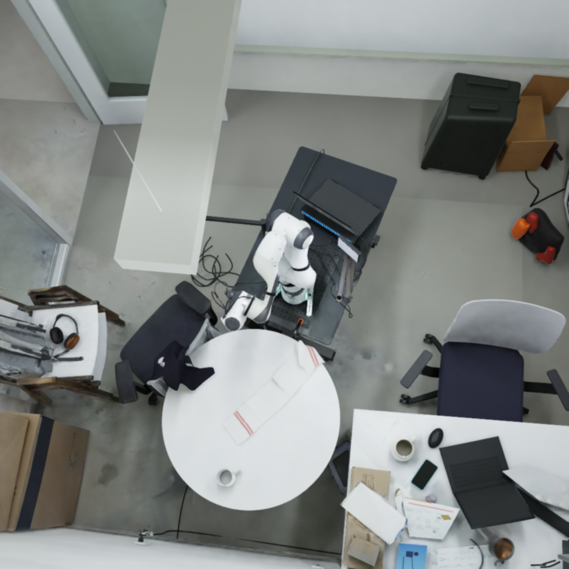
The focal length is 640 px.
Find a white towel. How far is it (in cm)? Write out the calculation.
Location: (283, 380)
Edges: (230, 434), (315, 348)
Size in the image = sqrt((315 - 230)^2 + (434 - 348)^2) = 121 px
Real size ≈ 61.4 cm
Distance = focal length * real size / size in the image = 640 * 61.4 / 121 = 324.8 cm
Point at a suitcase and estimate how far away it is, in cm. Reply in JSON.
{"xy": [477, 114], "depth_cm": 383.4}
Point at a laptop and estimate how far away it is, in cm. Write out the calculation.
Location: (474, 489)
Edges: (465, 442), (502, 524)
Size in the image = sqrt((502 - 465)^2 + (524 - 442)^2) = 90 px
Real size ≈ 41.5 cm
Distance = focal length * real size / size in the image = 640 * 41.5 / 90 = 295.1 cm
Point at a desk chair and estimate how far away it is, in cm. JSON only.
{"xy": [474, 352], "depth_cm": 353.3}
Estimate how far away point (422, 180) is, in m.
4.426
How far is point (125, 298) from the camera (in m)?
4.301
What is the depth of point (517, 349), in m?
3.464
